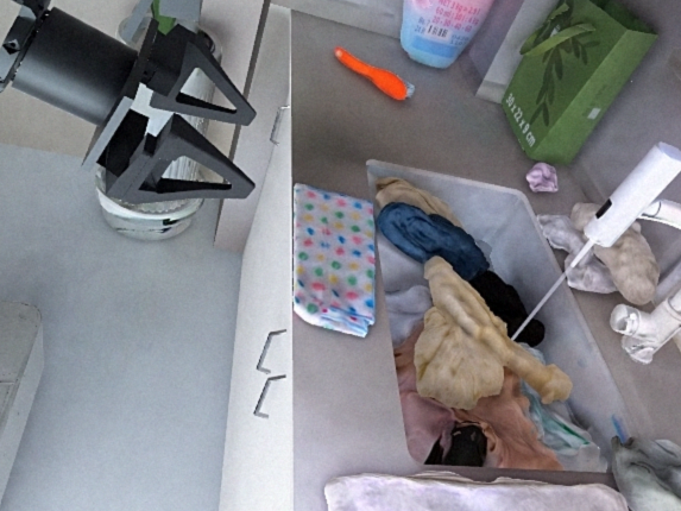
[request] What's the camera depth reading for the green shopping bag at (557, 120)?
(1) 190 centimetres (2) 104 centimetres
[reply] (2) 104 centimetres
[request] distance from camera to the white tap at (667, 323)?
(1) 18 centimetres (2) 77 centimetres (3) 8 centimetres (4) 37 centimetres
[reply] (2) 77 centimetres
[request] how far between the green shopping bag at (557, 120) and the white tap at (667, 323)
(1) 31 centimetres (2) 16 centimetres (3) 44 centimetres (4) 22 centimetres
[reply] (3) 44 centimetres
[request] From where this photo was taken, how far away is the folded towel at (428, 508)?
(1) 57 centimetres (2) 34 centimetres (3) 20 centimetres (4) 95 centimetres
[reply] (1) 57 centimetres
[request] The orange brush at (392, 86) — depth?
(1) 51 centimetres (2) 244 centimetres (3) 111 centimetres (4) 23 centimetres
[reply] (3) 111 centimetres
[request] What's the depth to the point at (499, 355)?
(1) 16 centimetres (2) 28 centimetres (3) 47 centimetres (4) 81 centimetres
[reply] (4) 81 centimetres
